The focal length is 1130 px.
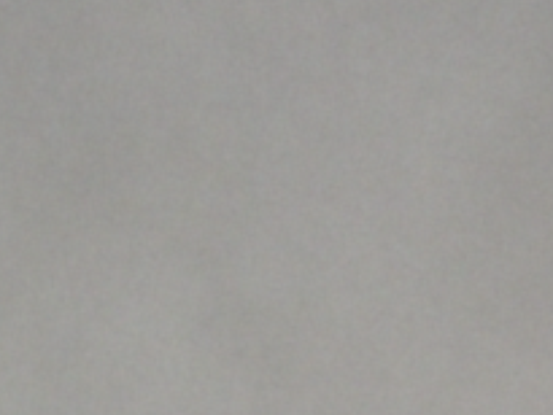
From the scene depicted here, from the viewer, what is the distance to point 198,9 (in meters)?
0.361

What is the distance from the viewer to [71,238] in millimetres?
377

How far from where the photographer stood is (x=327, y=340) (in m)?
0.408

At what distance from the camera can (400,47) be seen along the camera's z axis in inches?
14.91

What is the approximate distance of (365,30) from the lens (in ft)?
1.229

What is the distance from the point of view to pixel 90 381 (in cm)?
39.5

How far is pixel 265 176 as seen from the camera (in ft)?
1.259

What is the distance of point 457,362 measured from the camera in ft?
1.381

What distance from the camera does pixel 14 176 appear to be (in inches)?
14.42
